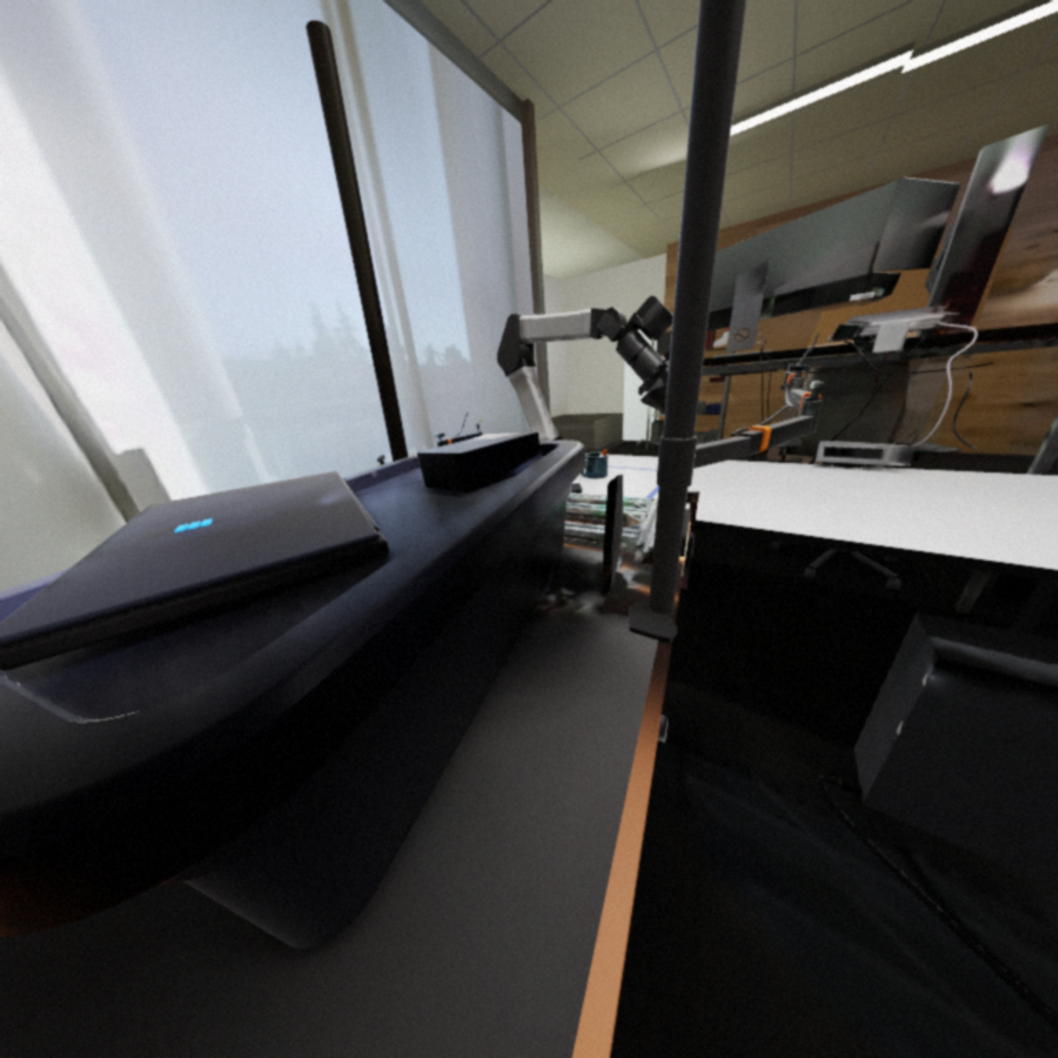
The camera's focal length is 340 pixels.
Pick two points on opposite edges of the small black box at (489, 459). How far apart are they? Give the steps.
Actual size ≈ 18.2 cm
Endpoints: (423, 477), (539, 447)
Size in the image = √((539 - 423)² + (477 - 447)²) = 120 px
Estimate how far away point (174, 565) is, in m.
0.253
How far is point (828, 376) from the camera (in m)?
1.938
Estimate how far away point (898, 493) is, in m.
1.011
